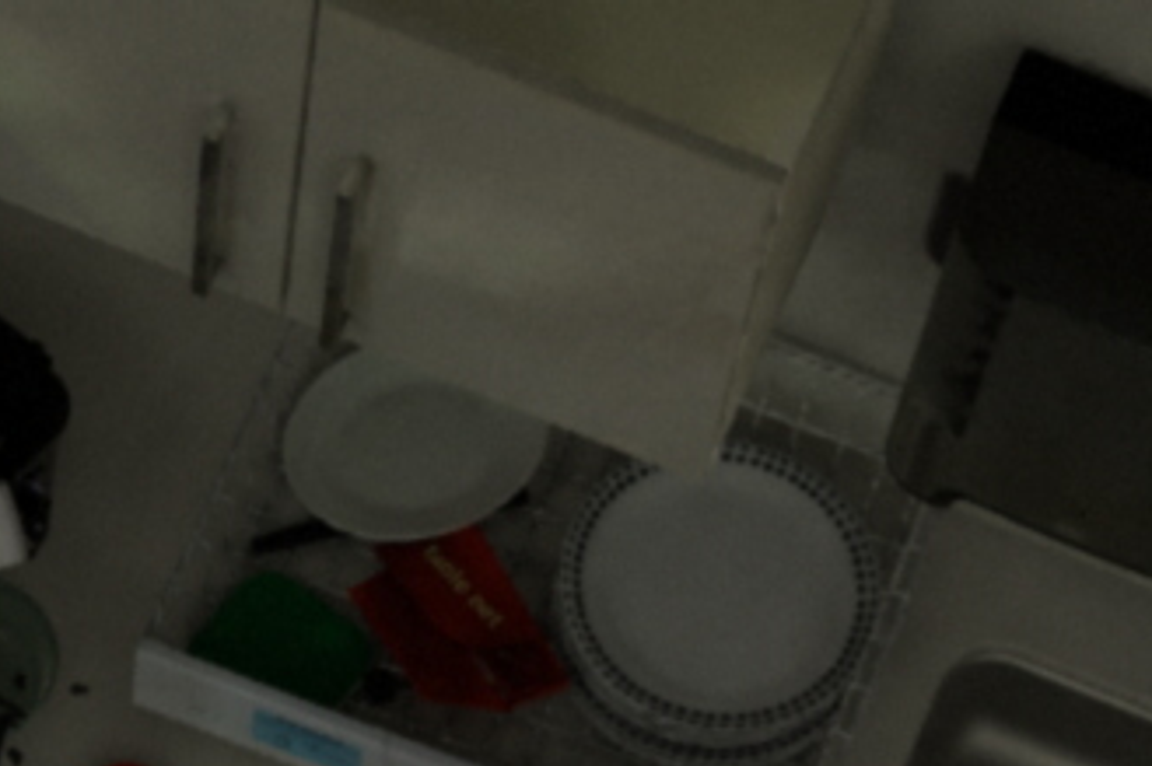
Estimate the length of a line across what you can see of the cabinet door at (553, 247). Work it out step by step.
True size ≈ 34.3 cm
Edges: (301, 158), (748, 317)
Size in pixels = sqrt((748 - 301)^2 + (317 - 158)^2) = 474 px
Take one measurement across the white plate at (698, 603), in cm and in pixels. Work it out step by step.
True size ≈ 26.1 cm
Edges: (567, 619), (875, 560)
Size in pixels = sqrt((875 - 567)^2 + (619 - 560)^2) = 314 px
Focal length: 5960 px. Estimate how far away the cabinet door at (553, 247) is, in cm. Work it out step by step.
Depth = focal length * true size / size in pixels = 5960 * 34.3 / 474 = 431.3 cm
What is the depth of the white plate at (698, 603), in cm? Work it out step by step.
Depth = focal length * true size / size in pixels = 5960 * 26.1 / 314 = 495.4 cm
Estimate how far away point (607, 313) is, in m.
4.299
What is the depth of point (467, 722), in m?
4.888
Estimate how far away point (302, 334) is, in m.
5.019
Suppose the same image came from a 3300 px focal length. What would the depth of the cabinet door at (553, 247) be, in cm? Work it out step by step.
Depth = focal length * true size / size in pixels = 3300 * 34.3 / 474 = 238.8 cm
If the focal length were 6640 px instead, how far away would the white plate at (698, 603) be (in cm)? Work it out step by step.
Depth = focal length * true size / size in pixels = 6640 * 26.1 / 314 = 551.9 cm
